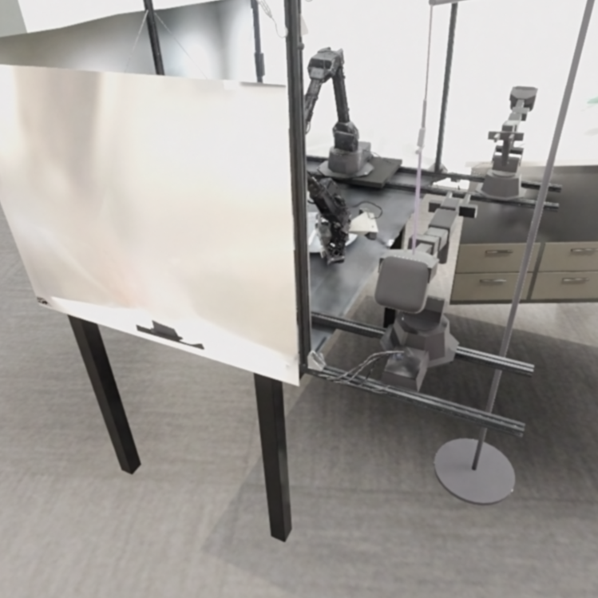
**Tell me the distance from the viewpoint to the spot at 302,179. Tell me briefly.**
855 mm from the camera.

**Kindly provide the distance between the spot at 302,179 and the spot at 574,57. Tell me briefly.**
Looks like 629 mm.

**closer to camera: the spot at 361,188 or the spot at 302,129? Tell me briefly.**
the spot at 302,129

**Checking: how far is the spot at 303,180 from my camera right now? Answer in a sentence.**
The depth is 871 mm.

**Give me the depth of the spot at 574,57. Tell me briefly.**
Close to 1023 mm.

